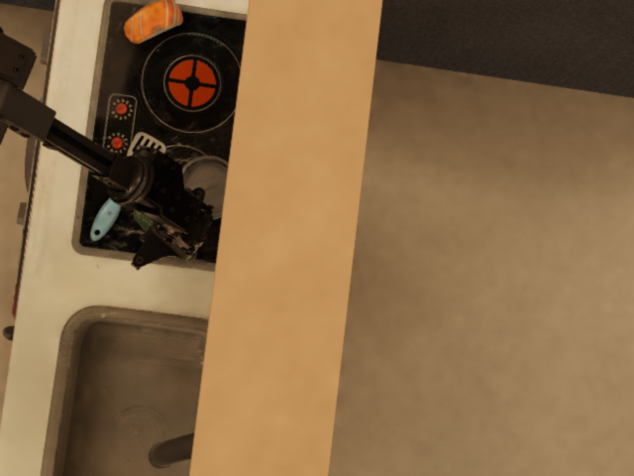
The spatula at (111, 210) and the spot at pixel (566, 288): distance (metres)? Round it. Just the number.
Answer:
1.0
Tell which is farther away: the spot at pixel (585, 303) or the spatula at (111, 210).
Answer:
spot at pixel (585, 303)
How far is the spot at pixel (369, 366) from the spot at pixel (52, 357) (metres)? Round it. Just the number.
Answer:
0.8
How far does the spot at pixel (369, 366) lie from the point of view of this shot (metres)? Round it. Just the number.
Answer:
2.7
I need to know which of the spot at pixel (566, 288) and the spot at pixel (52, 357) is farther from the camera.
Answer:
spot at pixel (566, 288)
